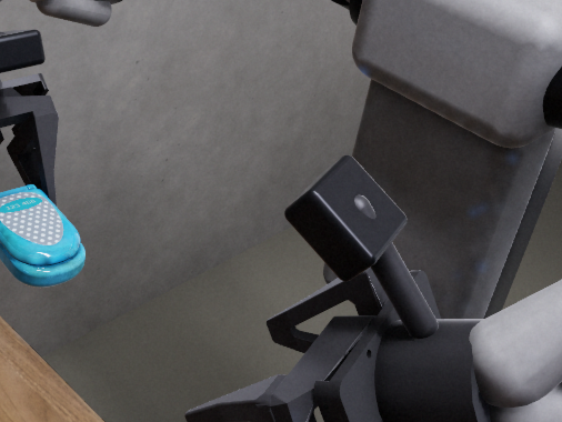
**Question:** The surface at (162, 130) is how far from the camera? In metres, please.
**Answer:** 1.98 m

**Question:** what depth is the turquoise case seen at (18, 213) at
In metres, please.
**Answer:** 0.63 m

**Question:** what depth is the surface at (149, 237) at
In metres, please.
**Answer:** 2.15 m

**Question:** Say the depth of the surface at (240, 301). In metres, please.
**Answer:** 2.35 m

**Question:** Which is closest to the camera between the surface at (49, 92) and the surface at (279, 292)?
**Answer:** the surface at (49, 92)

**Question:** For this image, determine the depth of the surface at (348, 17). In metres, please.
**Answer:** 2.30 m

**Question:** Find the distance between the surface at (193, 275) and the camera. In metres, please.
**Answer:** 2.39 m

